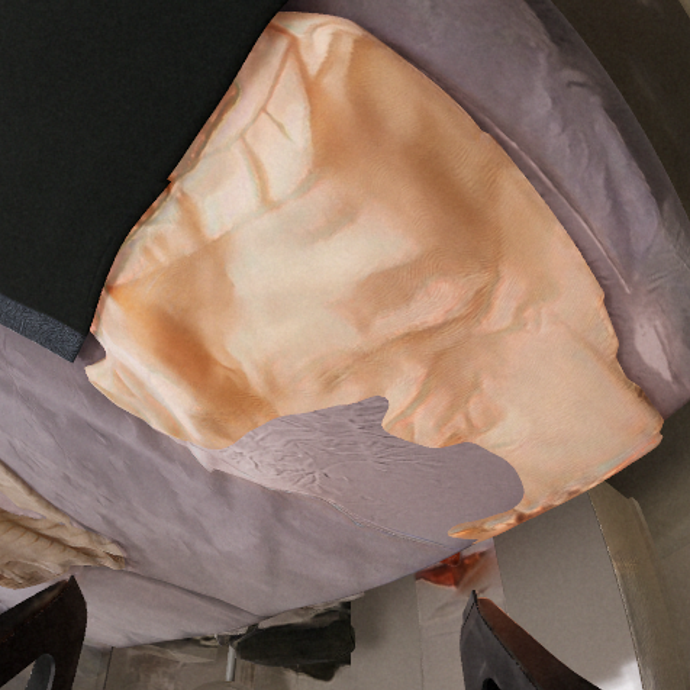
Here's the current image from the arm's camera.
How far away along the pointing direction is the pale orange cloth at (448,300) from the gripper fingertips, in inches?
Approximately 7.7 inches.
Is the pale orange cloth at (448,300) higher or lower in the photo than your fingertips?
Higher.
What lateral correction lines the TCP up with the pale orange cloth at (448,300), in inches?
Right: 3.9 inches.
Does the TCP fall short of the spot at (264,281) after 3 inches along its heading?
Yes.
